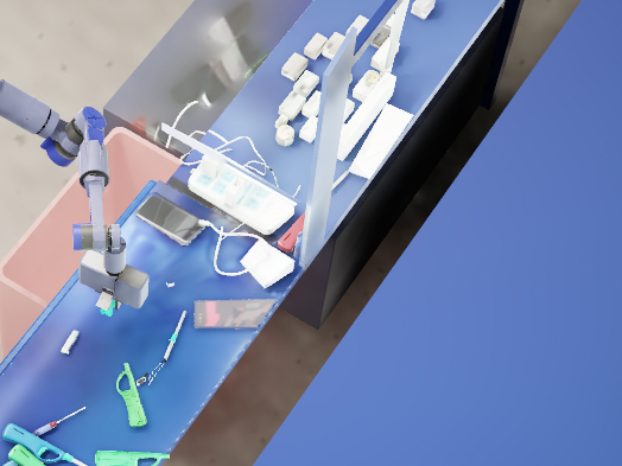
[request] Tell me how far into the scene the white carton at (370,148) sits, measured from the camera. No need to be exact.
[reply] roughly 4.7 m
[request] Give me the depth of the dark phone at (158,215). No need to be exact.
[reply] roughly 4.7 m
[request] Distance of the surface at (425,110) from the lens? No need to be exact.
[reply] roughly 5.3 m
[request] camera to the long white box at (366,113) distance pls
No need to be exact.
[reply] roughly 4.8 m
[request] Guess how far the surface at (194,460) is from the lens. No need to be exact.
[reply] roughly 5.2 m
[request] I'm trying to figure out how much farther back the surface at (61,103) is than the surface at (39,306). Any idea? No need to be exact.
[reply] roughly 0.9 m
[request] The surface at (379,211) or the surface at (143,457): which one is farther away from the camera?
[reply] the surface at (379,211)
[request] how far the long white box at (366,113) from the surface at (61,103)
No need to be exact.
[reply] roughly 1.3 m
